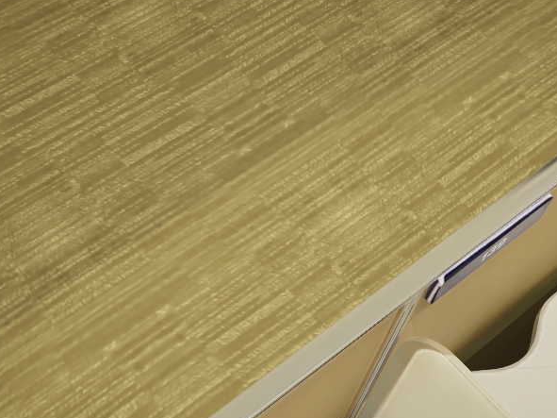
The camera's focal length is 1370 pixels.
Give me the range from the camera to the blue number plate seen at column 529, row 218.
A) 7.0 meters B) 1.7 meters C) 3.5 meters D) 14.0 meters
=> B)
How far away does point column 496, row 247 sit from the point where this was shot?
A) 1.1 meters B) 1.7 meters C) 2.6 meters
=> B)
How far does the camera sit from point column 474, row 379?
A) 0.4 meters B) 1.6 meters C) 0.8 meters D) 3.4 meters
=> B)
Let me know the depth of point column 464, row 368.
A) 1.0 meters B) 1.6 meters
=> B)
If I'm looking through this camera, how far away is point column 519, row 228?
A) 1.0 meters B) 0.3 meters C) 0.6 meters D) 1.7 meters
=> D)
